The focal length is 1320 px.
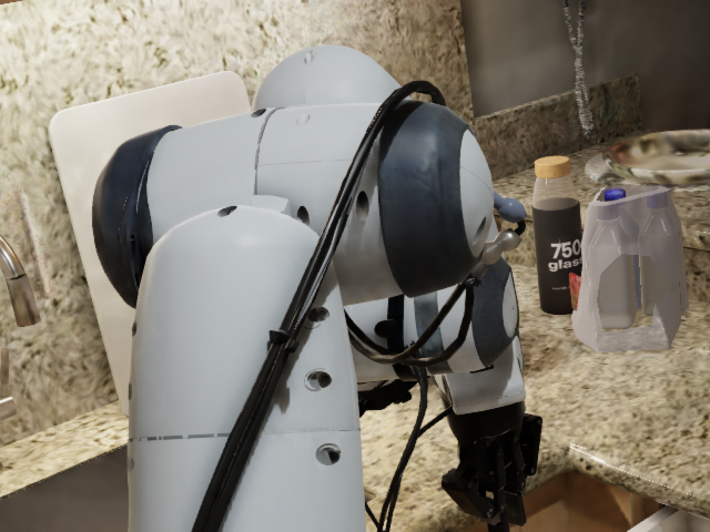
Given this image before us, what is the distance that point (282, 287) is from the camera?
588 millimetres

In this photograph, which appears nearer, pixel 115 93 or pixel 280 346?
pixel 280 346

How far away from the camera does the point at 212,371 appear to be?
57.4 centimetres

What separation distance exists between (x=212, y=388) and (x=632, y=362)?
4.099ft

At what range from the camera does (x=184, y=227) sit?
0.606m

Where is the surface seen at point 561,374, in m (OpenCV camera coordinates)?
(0.274, 0.143, 1.737)

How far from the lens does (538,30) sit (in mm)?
2316

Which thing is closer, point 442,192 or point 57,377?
point 442,192

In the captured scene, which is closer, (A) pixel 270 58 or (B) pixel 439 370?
(B) pixel 439 370

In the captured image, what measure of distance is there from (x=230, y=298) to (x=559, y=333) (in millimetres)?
1346

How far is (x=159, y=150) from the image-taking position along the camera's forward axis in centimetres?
70.0

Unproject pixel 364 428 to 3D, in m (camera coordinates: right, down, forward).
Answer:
(0.012, 0.204, 1.653)

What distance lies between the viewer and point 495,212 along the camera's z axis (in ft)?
7.168

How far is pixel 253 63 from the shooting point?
6.257 feet

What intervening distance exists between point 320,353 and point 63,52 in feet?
3.999

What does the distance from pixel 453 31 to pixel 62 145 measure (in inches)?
28.87

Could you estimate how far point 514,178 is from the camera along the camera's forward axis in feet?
7.453
